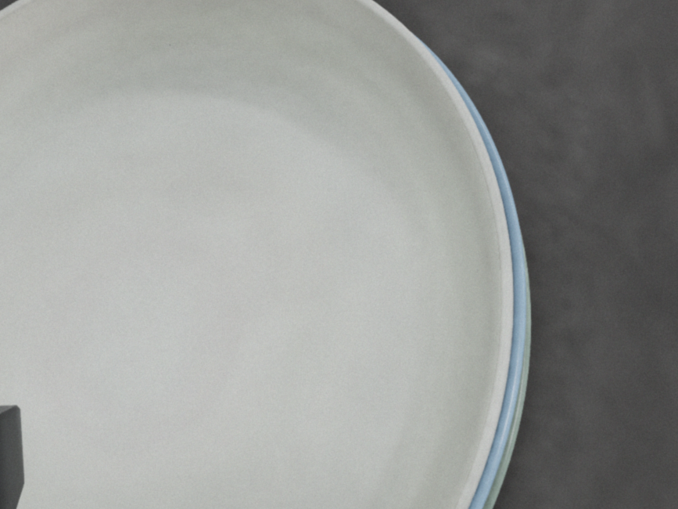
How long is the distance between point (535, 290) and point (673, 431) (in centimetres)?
4.5

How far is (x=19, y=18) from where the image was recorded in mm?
261

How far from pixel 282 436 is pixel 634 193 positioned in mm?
102

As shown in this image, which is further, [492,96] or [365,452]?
[492,96]

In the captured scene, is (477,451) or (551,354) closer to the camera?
(477,451)

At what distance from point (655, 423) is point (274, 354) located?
0.088 meters

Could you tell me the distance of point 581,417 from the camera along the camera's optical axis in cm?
21.4

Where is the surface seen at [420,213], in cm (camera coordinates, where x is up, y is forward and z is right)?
(1.0, 22.1, 1.9)

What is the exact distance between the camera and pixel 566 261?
0.227m

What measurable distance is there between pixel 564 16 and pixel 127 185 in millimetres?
126

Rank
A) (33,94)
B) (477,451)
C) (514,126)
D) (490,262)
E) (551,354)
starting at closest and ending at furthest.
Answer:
1. (477,451)
2. (490,262)
3. (551,354)
4. (514,126)
5. (33,94)

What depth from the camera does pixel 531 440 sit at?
0.708ft

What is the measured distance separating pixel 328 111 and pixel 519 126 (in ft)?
0.163

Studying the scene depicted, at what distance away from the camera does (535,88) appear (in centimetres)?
24.6

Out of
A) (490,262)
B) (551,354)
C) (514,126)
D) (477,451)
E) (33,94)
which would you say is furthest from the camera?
(33,94)

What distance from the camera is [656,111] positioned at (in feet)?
0.763

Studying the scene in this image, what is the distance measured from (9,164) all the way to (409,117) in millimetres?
123

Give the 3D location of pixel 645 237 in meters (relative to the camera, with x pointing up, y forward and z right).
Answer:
(0.004, 0.223, 0.073)

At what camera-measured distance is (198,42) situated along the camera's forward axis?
25.9cm

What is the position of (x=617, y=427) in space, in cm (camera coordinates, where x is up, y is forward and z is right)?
(-3.9, 21.0, 6.2)

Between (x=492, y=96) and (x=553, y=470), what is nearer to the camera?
(x=553, y=470)

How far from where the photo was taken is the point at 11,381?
0.810 feet

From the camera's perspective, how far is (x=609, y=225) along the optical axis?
0.227 metres
